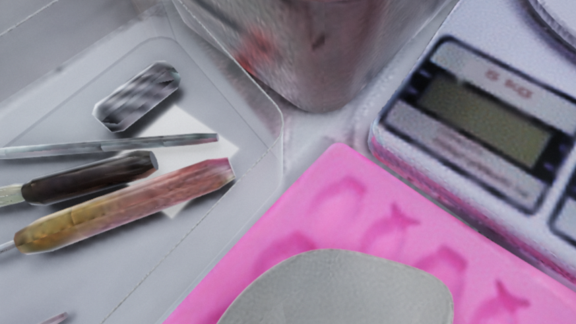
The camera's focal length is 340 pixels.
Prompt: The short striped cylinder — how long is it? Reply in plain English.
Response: The real-world length of the short striped cylinder comes to approximately 0.035 metres.

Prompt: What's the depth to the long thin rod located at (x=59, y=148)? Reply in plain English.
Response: From where the picture was taken, the long thin rod located at (x=59, y=148) is about 0.132 metres away.

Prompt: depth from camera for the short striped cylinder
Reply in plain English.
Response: In camera coordinates, the short striped cylinder has a depth of 0.136 metres.

